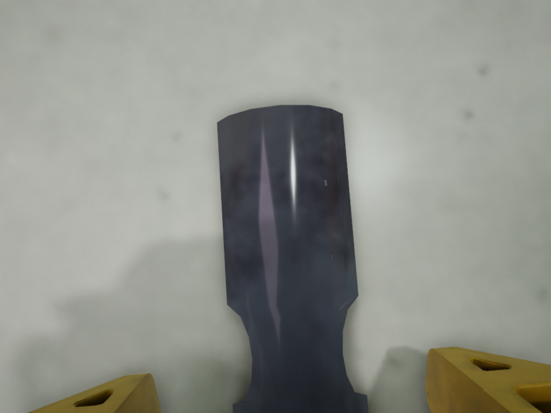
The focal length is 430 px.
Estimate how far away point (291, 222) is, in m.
0.099
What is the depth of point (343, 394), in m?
0.098
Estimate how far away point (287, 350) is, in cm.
9.7
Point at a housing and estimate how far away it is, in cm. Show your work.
Location: (297, 358)
Opposite edges: (224, 264), (355, 257)
Size in pixels = √((355 - 224)² + (264 - 257)²) = 131 px
Actual size ≈ 3.2 cm
Distance from the camera = focal length · actual size / size in pixels = 430 · 3.2 / 131 = 10.5 cm
